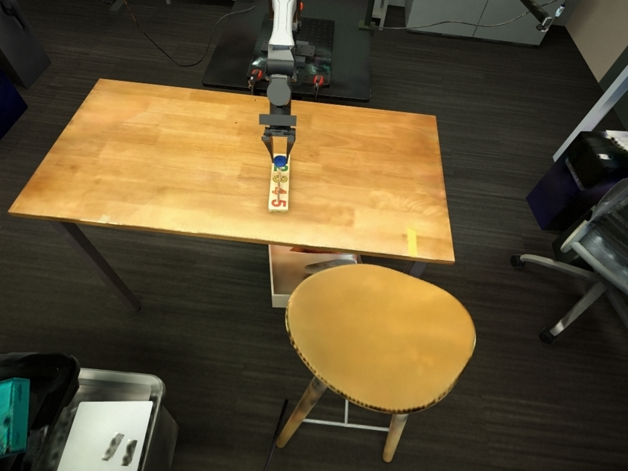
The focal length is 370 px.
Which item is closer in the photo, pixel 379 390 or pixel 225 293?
pixel 379 390

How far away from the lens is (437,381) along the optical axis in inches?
30.66

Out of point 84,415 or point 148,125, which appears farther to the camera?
point 148,125

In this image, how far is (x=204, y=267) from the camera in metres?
1.802

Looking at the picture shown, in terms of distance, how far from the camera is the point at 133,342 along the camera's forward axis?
5.205 ft

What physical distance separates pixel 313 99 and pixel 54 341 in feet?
6.608

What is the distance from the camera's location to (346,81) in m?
1.394

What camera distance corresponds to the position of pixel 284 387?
152.4 cm

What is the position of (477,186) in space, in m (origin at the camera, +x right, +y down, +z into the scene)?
(0.968, -0.292, 2.207)

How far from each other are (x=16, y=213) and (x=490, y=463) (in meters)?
1.783

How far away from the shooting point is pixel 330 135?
1.230m

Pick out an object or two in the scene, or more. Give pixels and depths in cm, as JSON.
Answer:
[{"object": "wooden peg stand", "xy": [280, 185], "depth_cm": 108.1}, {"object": "wooden stool", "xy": [412, 321], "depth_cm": 85.4}]

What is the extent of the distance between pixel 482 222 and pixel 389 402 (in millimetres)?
1561

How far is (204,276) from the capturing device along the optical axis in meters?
1.777

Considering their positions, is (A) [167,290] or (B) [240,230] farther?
(A) [167,290]

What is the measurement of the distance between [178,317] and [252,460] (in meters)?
0.664

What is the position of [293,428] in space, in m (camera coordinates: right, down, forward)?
(-0.066, 0.622, 1.198)

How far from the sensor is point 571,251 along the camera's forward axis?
6.017ft
